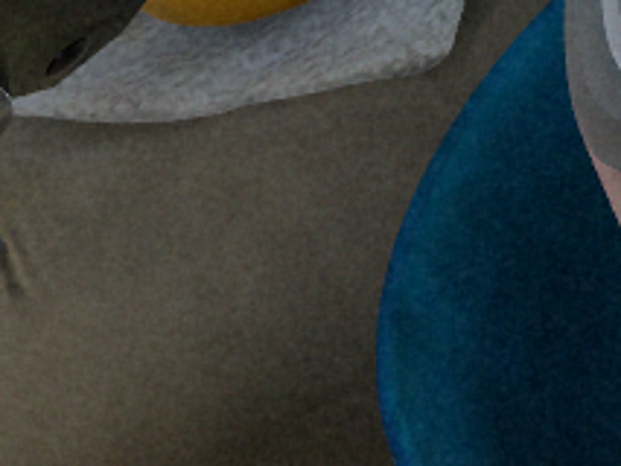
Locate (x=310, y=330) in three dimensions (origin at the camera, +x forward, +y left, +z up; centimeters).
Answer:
(37.8, 0.0, -1.2)

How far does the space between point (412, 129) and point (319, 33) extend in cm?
3.0

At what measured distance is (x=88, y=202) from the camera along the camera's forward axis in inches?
16.74

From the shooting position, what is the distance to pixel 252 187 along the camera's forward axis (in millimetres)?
407

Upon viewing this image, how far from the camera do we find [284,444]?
365 millimetres

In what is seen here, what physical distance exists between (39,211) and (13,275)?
0.01 meters

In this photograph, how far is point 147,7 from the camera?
43.6cm

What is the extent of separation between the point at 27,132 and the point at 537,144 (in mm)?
140

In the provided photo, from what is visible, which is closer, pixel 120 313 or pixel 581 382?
pixel 581 382

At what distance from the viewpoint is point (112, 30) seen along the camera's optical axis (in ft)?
0.79

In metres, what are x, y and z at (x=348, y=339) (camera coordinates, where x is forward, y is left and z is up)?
(0.373, -0.005, -0.013)

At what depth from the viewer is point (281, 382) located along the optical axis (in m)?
0.37

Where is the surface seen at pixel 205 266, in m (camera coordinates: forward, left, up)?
(0.400, 0.014, -0.004)

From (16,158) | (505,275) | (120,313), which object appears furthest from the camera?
(16,158)

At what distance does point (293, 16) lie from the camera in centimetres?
42.6

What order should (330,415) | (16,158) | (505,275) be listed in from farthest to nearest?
(16,158) → (330,415) → (505,275)

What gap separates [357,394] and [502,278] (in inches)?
2.03

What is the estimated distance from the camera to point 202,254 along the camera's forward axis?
1.319 ft

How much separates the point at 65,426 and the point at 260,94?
2.23 inches

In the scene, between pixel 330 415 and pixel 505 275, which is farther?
pixel 330 415

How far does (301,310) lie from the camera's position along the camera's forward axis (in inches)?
15.05

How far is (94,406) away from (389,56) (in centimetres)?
6.2
